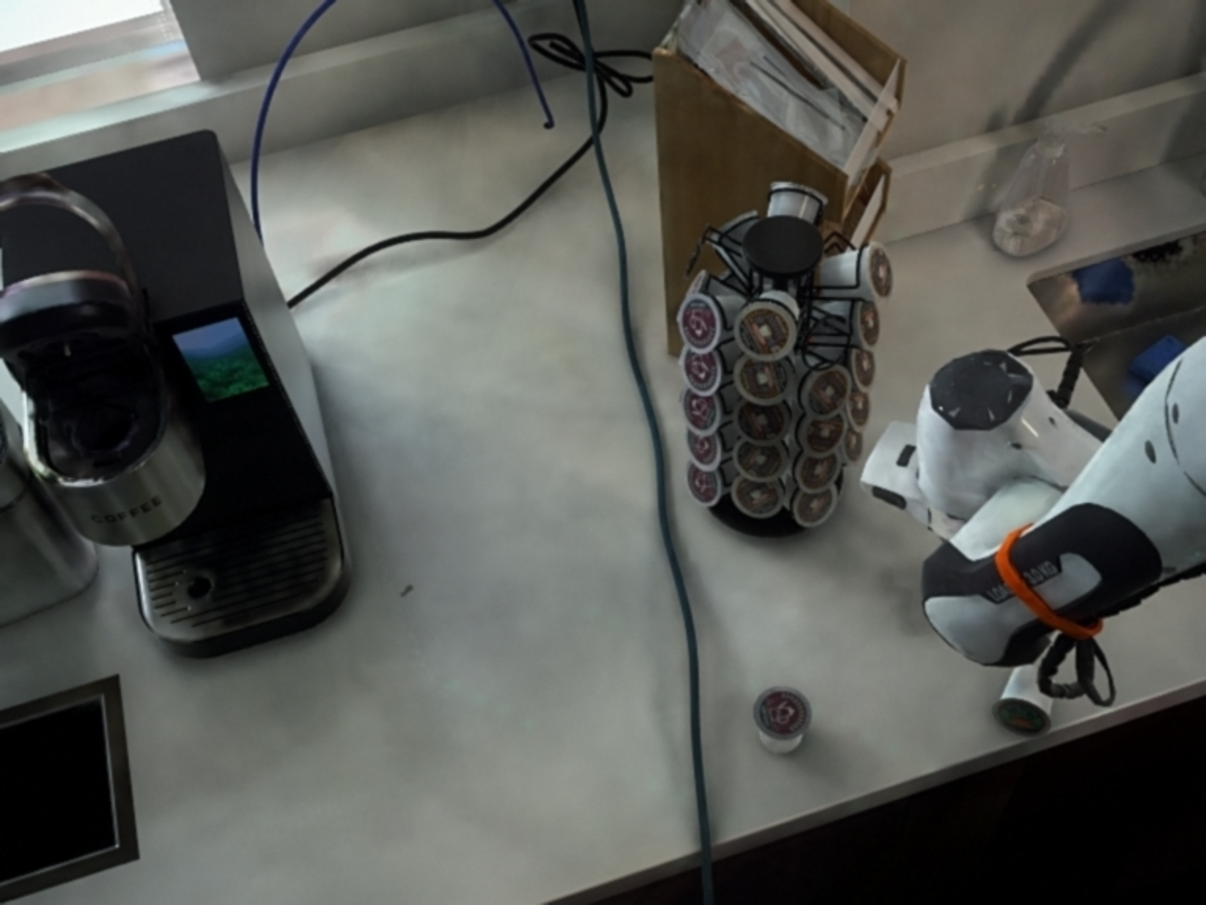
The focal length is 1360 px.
**20 centimetres of clearance, enough for the coffeemaker drip tray at (248, 588)? Answer yes or no.**
yes

**Measure the coffeemaker drip tray at (248, 588) for me, longest side. Report lengths in centimeters. No need to be exact. Write numbers in words.**
twenty-one centimetres

